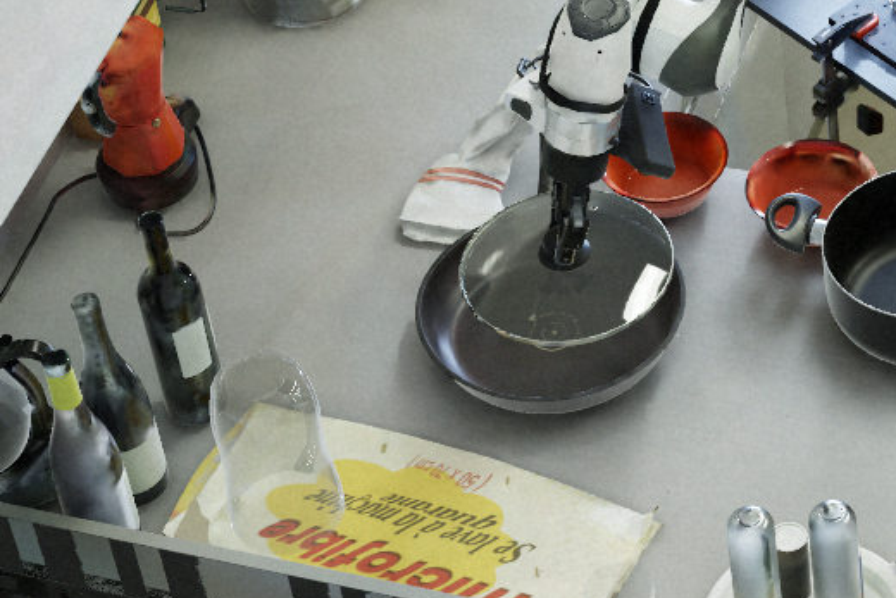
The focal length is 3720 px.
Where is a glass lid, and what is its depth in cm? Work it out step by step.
Pixel: (605, 305)
Edges: (458, 272), (673, 264)
Span in pixels = √((673 - 458)² + (272 - 264)²) = 215 px
True span ≈ 24.7 cm
Depth = focal length × true span / span in pixels = 3720 × 24.7 / 215 = 427.4 cm
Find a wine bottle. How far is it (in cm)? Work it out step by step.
Pixel: (95, 498)
Edges: (48, 453), (111, 435)
Span in pixels = √((111 - 48)² + (453 - 435)²) = 66 px
True span ≈ 7.1 cm
Depth = focal length × true span / span in pixels = 3720 × 7.1 / 66 = 400.2 cm
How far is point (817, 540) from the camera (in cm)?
381.0
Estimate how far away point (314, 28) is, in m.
4.752
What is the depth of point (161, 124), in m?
4.497
